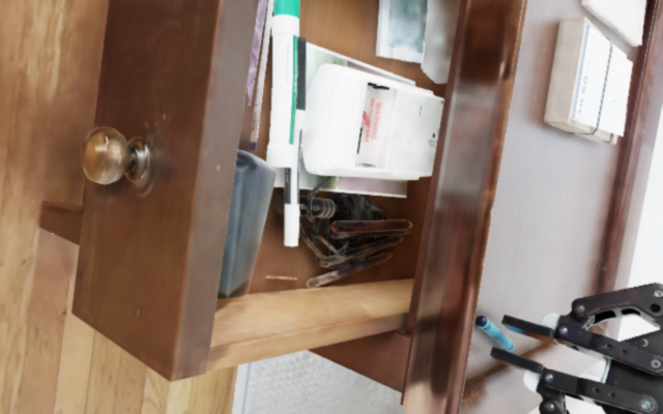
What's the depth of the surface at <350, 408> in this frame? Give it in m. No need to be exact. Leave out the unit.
1.46
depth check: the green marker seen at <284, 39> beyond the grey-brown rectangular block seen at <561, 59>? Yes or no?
no
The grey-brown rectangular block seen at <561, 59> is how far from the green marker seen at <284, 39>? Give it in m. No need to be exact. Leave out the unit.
0.22
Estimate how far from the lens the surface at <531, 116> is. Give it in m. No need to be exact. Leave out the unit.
0.40
